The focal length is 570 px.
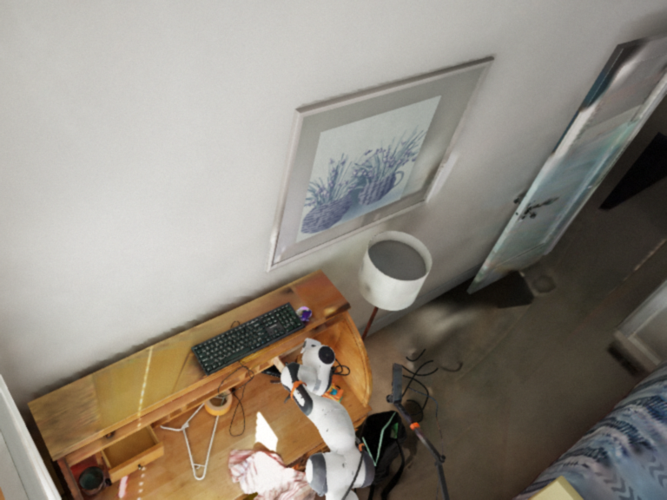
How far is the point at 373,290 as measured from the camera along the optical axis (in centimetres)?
259.5

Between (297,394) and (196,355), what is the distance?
454 mm

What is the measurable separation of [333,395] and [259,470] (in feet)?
1.549

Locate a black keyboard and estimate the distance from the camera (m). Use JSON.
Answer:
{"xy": [219, 345], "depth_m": 2.213}

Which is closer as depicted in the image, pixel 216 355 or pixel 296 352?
pixel 216 355

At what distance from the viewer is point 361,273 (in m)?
2.647

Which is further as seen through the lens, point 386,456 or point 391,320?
point 391,320

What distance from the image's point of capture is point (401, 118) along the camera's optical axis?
2176 mm

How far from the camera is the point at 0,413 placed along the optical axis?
0.776 m

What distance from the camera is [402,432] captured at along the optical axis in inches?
120.63

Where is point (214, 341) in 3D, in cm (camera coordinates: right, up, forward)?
(-46.2, -35.4, 221.9)

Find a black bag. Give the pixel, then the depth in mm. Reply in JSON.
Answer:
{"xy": [390, 441], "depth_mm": 2896}

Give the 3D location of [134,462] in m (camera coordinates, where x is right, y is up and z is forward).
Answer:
(-0.721, -0.768, 2.076)

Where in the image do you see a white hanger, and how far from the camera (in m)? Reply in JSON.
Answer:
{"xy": [182, 427], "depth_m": 2.419}

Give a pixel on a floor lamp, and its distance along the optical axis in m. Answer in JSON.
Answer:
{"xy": [407, 258], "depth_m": 2.663}

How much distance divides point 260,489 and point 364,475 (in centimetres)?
76.8

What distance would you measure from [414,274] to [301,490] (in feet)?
3.387

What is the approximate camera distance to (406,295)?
8.465 feet

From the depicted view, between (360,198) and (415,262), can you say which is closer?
(360,198)

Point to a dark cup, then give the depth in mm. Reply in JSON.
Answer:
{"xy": [89, 478], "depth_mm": 2199}

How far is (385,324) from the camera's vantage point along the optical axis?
3833 mm

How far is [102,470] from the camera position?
2162 mm
